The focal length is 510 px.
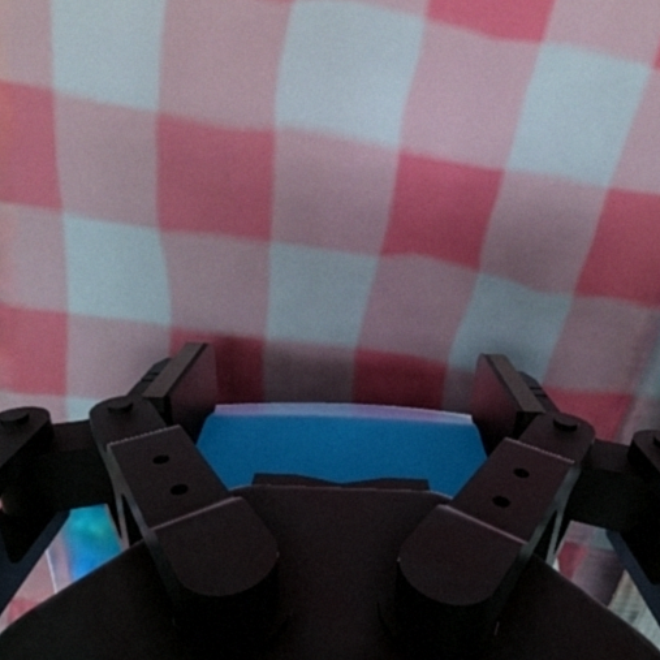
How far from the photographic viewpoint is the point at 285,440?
13.5cm

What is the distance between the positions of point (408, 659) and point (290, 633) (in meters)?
0.014

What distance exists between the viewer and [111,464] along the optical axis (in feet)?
0.288

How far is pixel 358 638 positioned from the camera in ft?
0.192

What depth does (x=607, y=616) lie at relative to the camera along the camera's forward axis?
0.202 feet

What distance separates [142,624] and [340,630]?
24 millimetres

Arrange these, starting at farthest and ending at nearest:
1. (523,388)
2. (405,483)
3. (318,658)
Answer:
(523,388) > (405,483) > (318,658)

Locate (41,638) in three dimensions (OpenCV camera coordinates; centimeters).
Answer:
(-3.3, 3.6, 5.8)

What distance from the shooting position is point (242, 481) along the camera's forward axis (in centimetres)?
12.4

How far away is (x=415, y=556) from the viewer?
2.35 inches

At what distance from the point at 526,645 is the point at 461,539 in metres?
0.014

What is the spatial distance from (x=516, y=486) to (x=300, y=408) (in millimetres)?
87

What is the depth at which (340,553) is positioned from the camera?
71 mm

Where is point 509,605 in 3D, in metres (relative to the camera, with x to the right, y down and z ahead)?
(0.023, 0.036, 0.063)

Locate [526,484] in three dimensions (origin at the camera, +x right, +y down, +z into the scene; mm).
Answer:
(31, 24, 77)

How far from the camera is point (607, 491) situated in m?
0.099

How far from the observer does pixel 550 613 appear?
0.062m

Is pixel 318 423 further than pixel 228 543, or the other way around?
pixel 318 423

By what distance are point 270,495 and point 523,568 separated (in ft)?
0.132

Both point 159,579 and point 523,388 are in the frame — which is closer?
point 159,579

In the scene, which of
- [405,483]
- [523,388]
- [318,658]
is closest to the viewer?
[318,658]

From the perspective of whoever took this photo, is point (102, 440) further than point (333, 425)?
No

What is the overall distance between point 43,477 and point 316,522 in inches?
2.34
